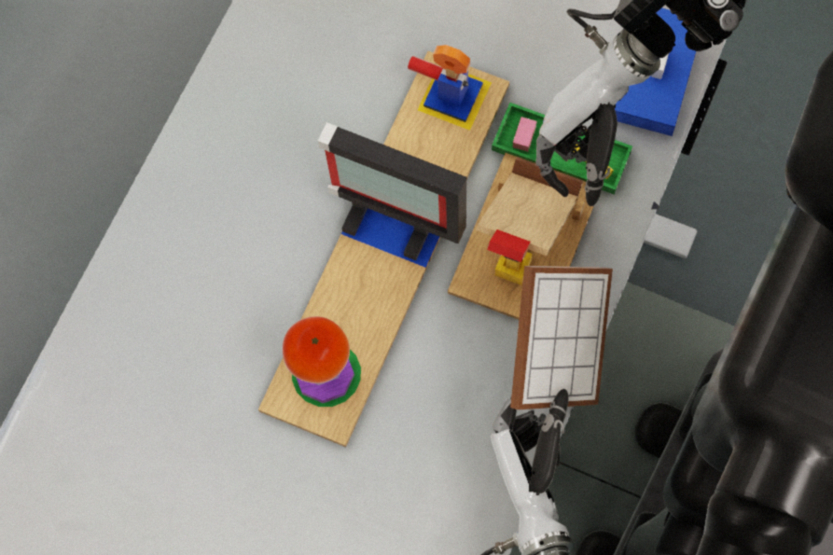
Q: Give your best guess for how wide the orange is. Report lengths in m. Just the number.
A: 0.07
